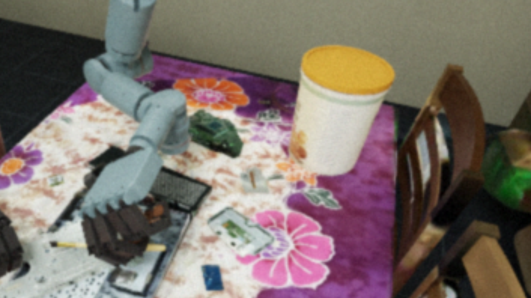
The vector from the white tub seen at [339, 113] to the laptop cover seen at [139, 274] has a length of 19.2 in.
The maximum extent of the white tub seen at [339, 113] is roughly 10.7 in.
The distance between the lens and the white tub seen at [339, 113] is 35.5 in.
